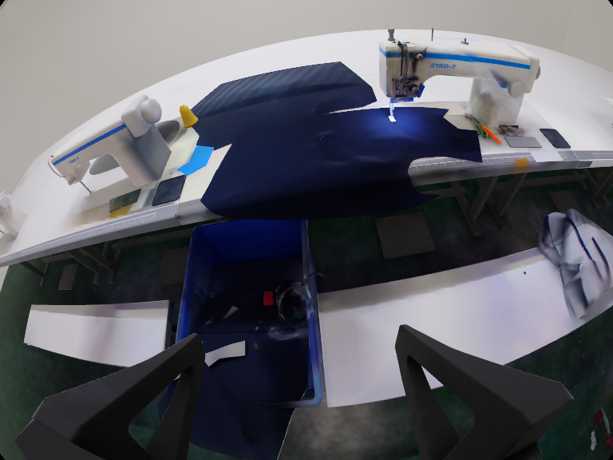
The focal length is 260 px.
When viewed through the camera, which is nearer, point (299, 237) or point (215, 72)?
point (299, 237)

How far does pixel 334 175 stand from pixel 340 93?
15.83 inches

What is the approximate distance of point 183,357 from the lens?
0.281 ft

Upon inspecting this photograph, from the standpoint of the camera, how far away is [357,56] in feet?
3.151

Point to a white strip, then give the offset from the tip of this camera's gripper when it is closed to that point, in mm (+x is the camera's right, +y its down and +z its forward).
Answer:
(226,351), offset (-226, 298, 561)

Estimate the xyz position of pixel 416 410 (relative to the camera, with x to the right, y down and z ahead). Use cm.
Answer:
(4.3, 7.1, 7.9)

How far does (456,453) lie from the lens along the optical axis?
0.049 metres

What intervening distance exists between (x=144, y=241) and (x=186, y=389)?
1621mm

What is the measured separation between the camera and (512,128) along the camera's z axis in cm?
56.2

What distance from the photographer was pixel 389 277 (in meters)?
1.134

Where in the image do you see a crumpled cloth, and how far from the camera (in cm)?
[585,278], 47.7 cm

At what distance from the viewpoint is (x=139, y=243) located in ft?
4.631

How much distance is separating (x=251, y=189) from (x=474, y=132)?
2.021 feet

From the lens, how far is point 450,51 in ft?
1.450

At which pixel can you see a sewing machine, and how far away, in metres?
[412,56], 0.469 metres

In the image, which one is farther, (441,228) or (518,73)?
(441,228)

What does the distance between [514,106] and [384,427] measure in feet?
3.898

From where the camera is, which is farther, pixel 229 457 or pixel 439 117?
pixel 229 457

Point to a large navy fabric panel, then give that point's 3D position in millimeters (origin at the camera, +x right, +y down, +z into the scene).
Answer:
[296,171], at (-23, -134, 588)

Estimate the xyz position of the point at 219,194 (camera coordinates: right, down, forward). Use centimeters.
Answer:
(-21.0, -8.5, 60.1)

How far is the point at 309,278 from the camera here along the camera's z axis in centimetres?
72.9
